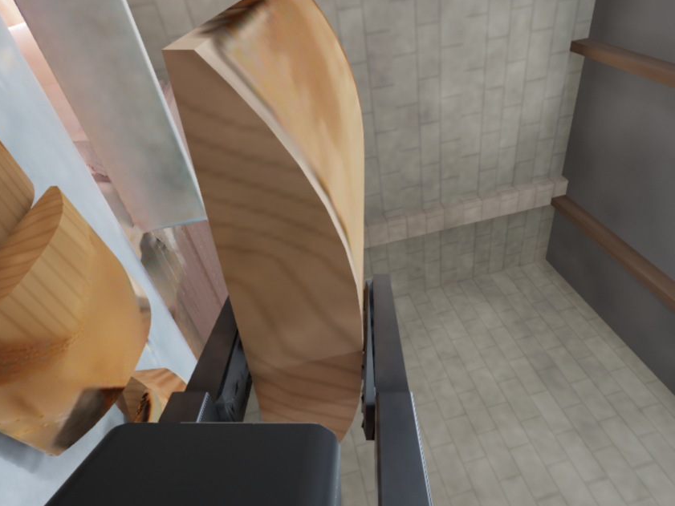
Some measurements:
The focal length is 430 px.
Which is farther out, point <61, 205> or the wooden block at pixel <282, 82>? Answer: Point <61, 205>.
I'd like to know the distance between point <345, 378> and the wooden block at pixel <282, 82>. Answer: 6.9 cm.
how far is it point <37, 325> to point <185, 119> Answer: 20.3 cm.
